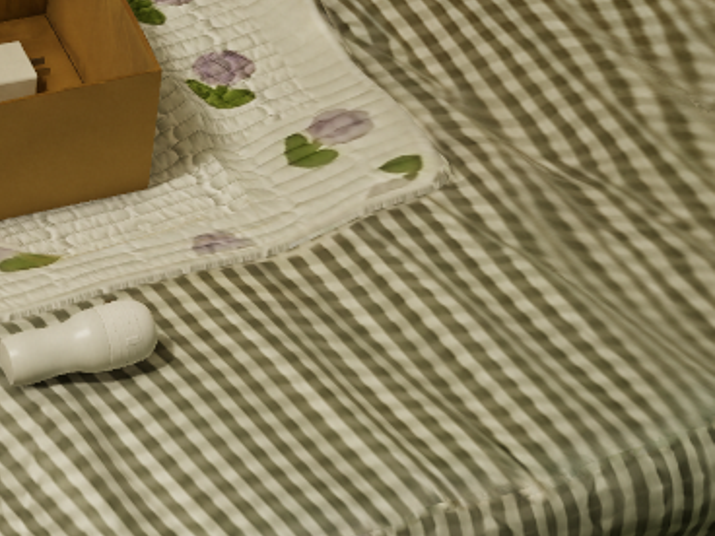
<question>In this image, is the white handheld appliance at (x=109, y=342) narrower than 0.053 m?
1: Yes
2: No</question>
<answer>1: Yes</answer>
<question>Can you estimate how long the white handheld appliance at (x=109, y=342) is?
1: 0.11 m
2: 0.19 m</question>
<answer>1: 0.11 m</answer>
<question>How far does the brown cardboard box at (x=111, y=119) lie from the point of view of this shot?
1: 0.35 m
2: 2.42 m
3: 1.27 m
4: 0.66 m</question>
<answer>2: 2.42 m</answer>
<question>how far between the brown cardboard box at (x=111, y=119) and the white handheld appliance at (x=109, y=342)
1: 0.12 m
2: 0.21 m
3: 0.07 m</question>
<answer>2: 0.21 m</answer>
